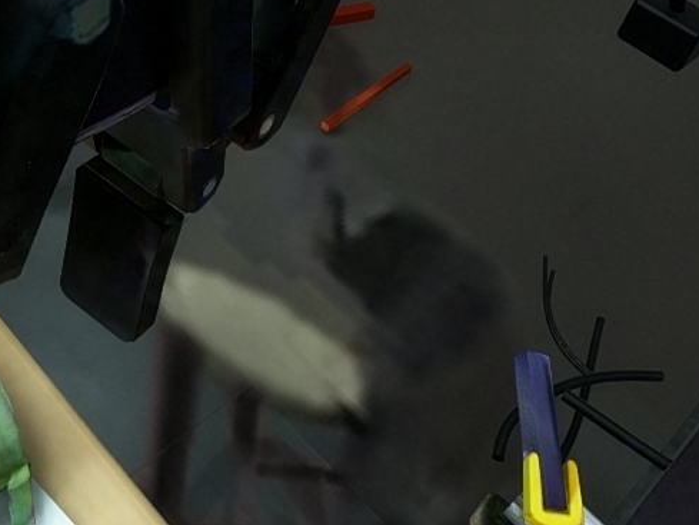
1. In the actual world, point <197, 152> is how far from point <661, 481>?
Approximately 47.2 cm
2. In the actual world, point <23, 246> is how far from point <535, 494>?
Approximately 38.1 cm
3. In the actual world, point <82, 302> is how far from point <43, 208>?
Approximately 8.6 cm
4. Which is the more distant of point <521, 505> and point <197, 152>?
Point <521, 505>
5. What's the range from the camera to point <82, 302>?
Approximately 17.4 cm
